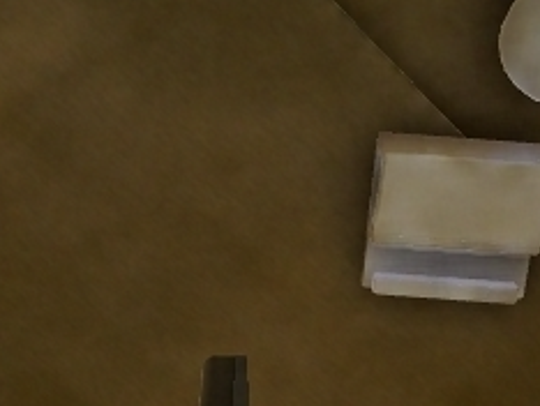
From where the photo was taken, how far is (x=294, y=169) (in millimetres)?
299

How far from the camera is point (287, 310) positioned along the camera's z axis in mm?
312

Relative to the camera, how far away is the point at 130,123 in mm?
296

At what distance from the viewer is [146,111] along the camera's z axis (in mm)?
295

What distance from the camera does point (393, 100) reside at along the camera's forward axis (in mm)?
292

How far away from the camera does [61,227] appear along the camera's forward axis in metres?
0.306

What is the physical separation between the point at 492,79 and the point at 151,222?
96mm

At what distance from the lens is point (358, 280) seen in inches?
12.16

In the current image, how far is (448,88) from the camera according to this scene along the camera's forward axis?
0.970 ft

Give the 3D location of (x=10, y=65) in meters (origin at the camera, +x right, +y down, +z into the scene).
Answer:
(-0.065, -0.034, 0.292)

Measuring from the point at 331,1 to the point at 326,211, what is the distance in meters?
0.054

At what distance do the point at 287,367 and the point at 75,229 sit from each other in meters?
0.069

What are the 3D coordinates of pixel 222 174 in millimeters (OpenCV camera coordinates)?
(-12, -7, 300)
